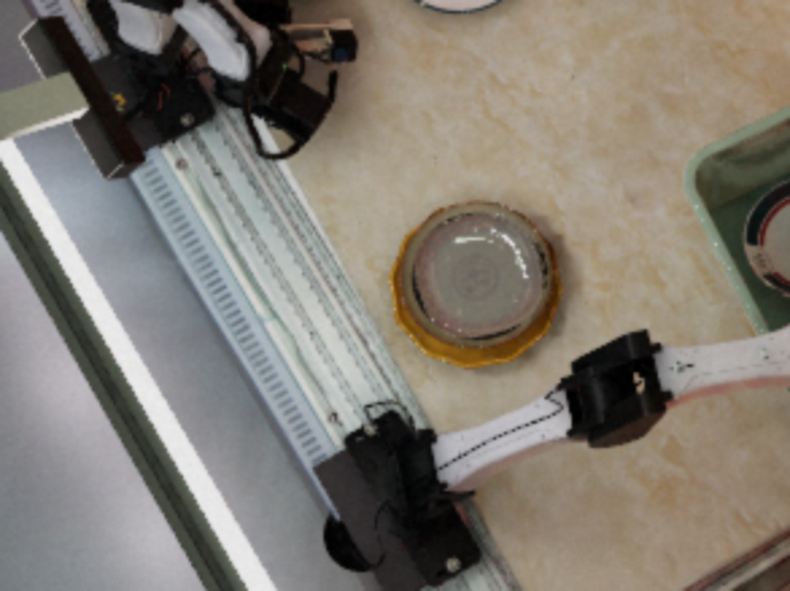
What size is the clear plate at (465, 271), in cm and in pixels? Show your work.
Actual span ≈ 14.1 cm
Edges: (420, 293), (538, 253)
Span in the image = sqrt((538 - 420)^2 + (293 - 253)^2) = 125 px
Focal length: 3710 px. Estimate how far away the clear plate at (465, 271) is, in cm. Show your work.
Distance = focal length * actual span / span in the image = 3710 * 14.1 / 125 = 418.5 cm
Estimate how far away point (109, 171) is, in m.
3.367
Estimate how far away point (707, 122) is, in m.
4.353
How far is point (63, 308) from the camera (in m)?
3.209
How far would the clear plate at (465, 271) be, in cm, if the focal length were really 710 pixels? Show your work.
Distance = focal length * actual span / span in the image = 710 * 14.1 / 125 = 80.1 cm
